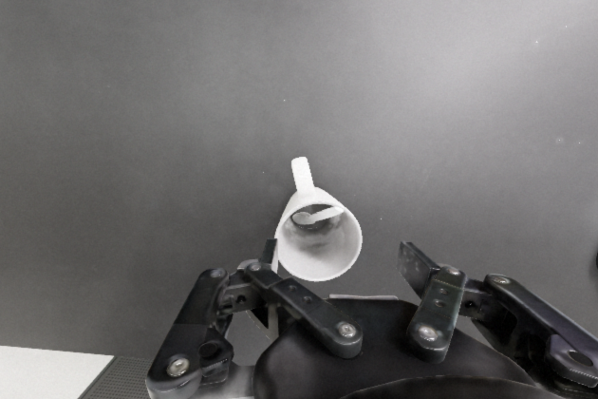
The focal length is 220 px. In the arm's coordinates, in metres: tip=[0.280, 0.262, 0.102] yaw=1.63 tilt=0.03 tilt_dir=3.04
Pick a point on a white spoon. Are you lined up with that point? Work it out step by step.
White spoon: at (331, 211)
Going straight down, the gripper lands at: (323, 216)
Error right in the picture ≈ 0.003 m
Error up in the picture ≈ 0.014 m
Picture right, in the arm's axes = (cos(yaw), sin(yaw)) = (cos(1.63), sin(1.63)) = (-0.059, 0.998)
Picture up, in the arm's axes = (-sin(yaw), cos(yaw)) = (-0.998, -0.059)
Move = error right × picture right + error up × picture up = 0.003 × (-0.059, 0.998) + 0.014 × (-0.998, -0.059) = (-0.014, 0.002) m
Target = tip + move = (0.280, 0.262) + (-0.014, 0.002) = (0.266, 0.264) m
Distance to move = √((-0.014)² + 0.002²) = 0.014 m
Lined up (within 0.02 m)? 0.014 < 0.02, so yes
